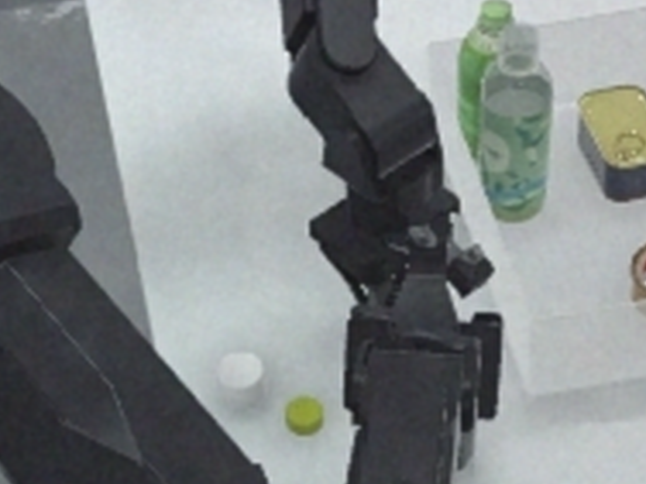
depth of the yellow topped tin can seen at 627,118 ... 5.1 feet
point 159,39 compared to point 400,259, nearer ... point 400,259
est. distance point 400,259 to the yellow topped tin can seen at 627,118 ... 1.0 feet
point 286,190 to point 585,423 straight line ... 1.2 feet
3D dist point 159,39 to point 348,166 ... 1.6 feet
distance camera to point 348,166 ... 4.3 feet
direct distance point 403,22–point 231,118 ... 0.7 feet
